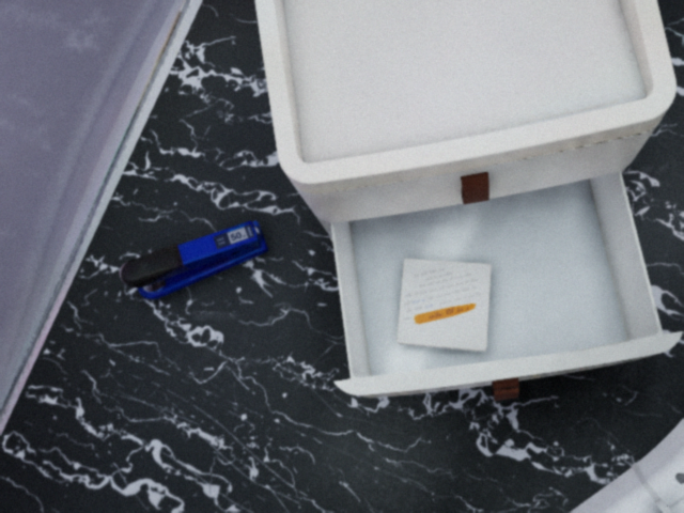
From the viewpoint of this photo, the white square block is 574 mm away.
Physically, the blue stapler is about 149 mm in length.
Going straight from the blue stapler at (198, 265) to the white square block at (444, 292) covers 276 mm.
